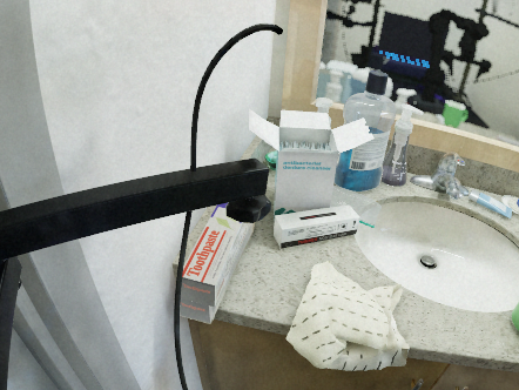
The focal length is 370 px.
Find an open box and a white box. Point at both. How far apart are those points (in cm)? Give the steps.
Open box: pixel (311, 185), depth ≈ 65.9 cm
White box: pixel (339, 221), depth ≈ 66.8 cm
Difference across the image ≈ 8.2 cm
Depth difference = 66.8 - 65.9 = 0.9 cm
Distance = sqrt(difference across the image^2 + depth difference^2) = sqrt(8.2^2 + 0.9^2) = 8.2 cm
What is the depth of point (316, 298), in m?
0.51
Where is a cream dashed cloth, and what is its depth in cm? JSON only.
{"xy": [336, 322], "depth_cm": 49.1}
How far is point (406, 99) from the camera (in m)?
0.82
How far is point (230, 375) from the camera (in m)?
0.71
